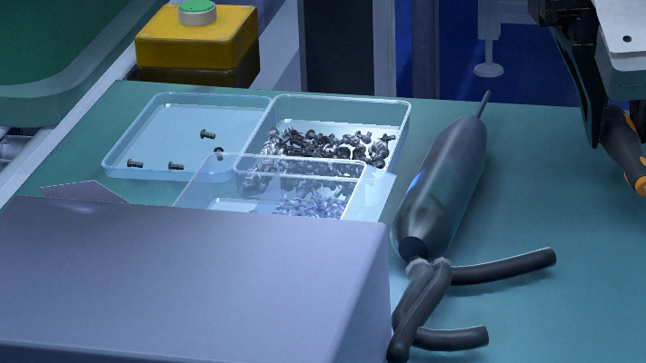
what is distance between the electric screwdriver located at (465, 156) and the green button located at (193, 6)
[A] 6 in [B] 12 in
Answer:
[B]
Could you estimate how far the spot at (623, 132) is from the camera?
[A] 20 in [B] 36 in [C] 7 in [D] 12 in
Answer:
[B]
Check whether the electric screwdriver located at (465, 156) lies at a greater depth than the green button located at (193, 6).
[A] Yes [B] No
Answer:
[B]
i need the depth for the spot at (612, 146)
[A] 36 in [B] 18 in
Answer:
[A]
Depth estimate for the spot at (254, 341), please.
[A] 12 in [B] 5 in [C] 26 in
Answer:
[C]
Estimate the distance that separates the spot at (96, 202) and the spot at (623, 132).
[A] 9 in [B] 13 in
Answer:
[B]
